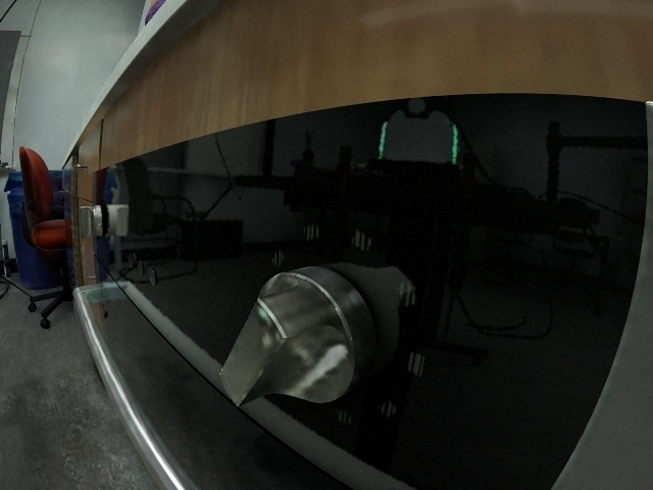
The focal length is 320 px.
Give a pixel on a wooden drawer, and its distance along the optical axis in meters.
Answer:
(89, 166), 0.547 meters

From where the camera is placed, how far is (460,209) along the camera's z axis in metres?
0.064

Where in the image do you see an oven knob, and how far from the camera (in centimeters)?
[335, 353], 7.4 centimeters

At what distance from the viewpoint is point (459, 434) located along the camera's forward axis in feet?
0.215

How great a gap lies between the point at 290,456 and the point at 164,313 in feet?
0.402

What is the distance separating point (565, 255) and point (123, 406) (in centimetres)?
22.3

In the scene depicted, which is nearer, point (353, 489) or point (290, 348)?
point (290, 348)

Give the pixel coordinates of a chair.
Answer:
(51, 233)

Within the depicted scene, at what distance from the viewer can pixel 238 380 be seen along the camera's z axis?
7.6 centimetres

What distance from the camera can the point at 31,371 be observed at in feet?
2.798

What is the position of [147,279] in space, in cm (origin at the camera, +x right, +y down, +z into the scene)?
(-12.7, 2.4, 20.5)

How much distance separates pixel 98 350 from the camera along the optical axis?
0.689 ft

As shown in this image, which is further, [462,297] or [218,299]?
[218,299]

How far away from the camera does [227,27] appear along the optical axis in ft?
0.537

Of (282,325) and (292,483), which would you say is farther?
(292,483)

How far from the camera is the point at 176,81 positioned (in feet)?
0.706

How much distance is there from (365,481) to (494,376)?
6.0 cm

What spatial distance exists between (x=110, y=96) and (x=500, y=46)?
479 mm

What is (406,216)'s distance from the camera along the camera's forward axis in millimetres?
73

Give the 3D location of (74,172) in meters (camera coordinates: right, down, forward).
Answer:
(-0.755, -0.219, 0.747)
